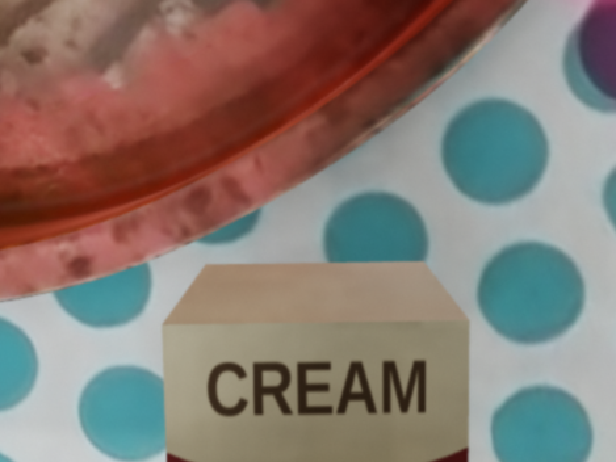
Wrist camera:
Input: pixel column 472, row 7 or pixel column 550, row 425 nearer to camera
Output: pixel column 472, row 7
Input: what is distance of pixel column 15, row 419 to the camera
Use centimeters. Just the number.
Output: 20.0
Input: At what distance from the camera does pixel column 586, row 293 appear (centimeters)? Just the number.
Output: 18.8
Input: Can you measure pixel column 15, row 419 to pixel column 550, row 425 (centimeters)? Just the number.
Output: 13.3
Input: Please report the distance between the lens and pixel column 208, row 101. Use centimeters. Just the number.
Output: 18.5
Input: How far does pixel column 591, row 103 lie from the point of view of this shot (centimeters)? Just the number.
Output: 18.2
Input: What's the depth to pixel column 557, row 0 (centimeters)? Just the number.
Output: 18.0
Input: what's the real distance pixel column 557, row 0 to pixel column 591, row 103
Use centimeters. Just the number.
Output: 2.5
